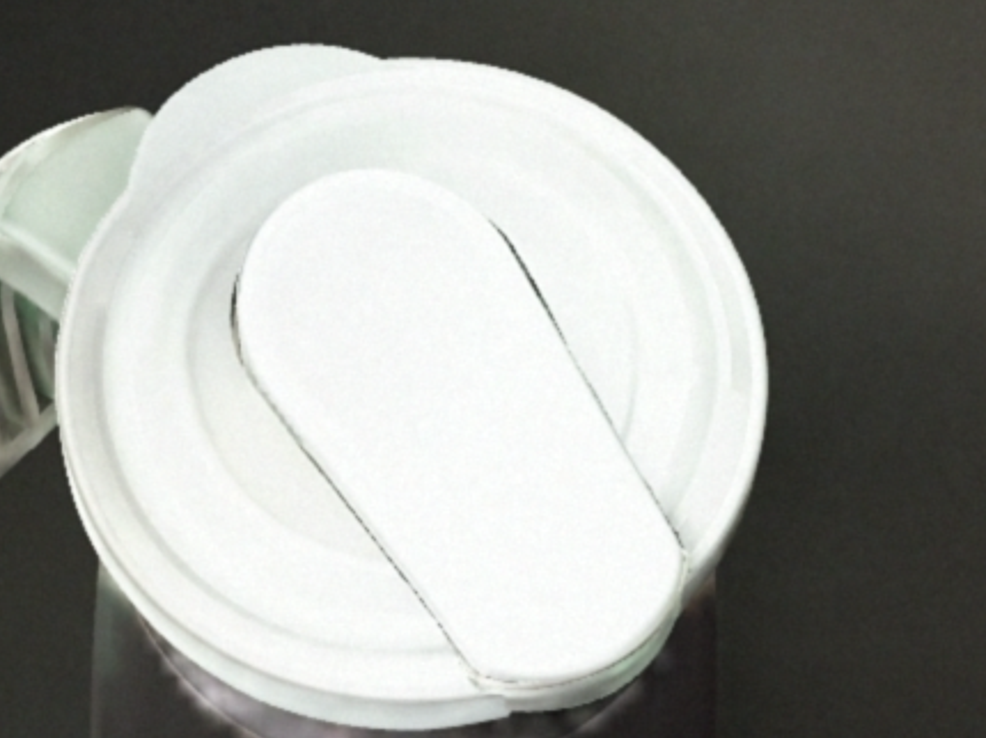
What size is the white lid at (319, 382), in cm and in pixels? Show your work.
Real span: about 8.7 cm
Edge pixels: (57, 352), (763, 435)
Apparent span = sqrt((763 - 57)^2 + (435 - 352)^2) = 711 px
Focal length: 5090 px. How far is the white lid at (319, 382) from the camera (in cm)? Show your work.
Distance = focal length * real span / apparent span = 5090 * 8.7 / 711 = 62.3 cm
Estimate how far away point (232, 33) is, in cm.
90.8
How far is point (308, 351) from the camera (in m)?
0.619
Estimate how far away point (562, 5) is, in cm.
91.3
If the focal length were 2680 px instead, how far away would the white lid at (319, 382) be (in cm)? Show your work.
Distance = focal length * real span / apparent span = 2680 * 8.7 / 711 = 32.8 cm
